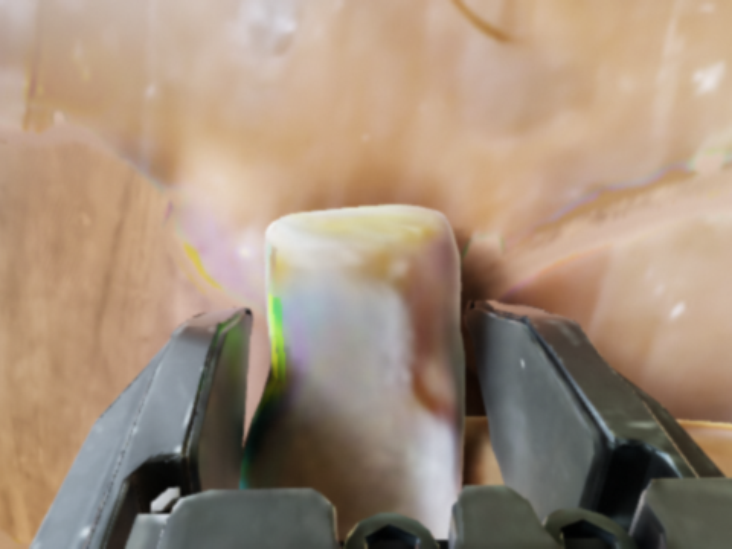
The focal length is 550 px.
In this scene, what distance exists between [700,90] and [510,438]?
0.070 m

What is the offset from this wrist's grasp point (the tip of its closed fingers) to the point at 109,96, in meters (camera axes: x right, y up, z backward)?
(-0.054, 0.046, -0.007)

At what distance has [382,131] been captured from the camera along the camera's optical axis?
111mm

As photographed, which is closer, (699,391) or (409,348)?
(409,348)

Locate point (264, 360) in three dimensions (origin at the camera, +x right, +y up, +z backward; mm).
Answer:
(-24, -20, -129)

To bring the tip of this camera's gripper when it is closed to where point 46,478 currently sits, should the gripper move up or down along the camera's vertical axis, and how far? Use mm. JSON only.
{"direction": "down", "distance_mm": 50}

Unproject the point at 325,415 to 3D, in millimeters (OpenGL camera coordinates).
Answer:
(-6, -22, -87)

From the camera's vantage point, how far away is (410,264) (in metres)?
0.082

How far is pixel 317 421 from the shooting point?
0.087 m

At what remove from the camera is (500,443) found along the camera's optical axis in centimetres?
9.0

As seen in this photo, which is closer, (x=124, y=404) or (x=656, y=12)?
(x=124, y=404)

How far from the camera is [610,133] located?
105 millimetres

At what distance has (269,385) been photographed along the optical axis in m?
0.093

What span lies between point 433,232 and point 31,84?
9.8cm

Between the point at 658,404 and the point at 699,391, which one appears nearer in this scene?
the point at 658,404

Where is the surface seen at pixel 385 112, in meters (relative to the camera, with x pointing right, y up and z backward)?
(0.004, 0.032, -0.110)

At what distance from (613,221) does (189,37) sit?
0.301 feet

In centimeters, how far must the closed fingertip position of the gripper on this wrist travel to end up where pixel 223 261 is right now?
3.5

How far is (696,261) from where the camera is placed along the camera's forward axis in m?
0.109

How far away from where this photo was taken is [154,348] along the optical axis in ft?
0.436

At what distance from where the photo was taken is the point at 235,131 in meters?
0.115

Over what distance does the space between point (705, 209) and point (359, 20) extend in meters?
0.073

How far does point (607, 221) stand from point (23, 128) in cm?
12.7

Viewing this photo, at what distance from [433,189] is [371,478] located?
0.185ft

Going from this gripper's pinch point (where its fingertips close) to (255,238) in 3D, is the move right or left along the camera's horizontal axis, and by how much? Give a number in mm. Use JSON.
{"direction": "left", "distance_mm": 23}
